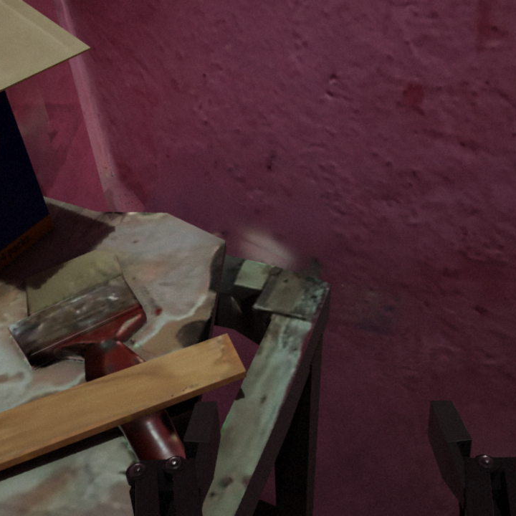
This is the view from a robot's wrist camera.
Between the spot at pixel (107,285) and the spot at pixel (117,328), which sits closer to the tool tip?
A) the spot at pixel (107,285)
B) the spot at pixel (117,328)

B

Quick one: fingertip distance to the red handled paint brush at pixel (62,299)?
A) 50 cm
B) 30 cm

B

